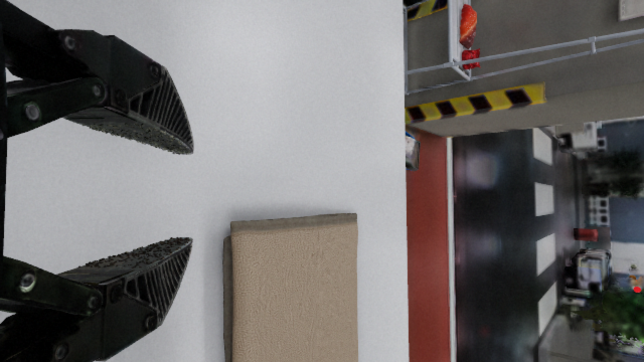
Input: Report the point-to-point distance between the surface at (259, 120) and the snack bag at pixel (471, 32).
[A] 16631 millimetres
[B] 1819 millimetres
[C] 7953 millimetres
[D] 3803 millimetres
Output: B
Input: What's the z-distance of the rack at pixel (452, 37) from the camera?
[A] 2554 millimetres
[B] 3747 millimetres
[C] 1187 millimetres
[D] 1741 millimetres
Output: D
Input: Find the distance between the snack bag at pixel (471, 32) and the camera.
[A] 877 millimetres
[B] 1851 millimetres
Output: B
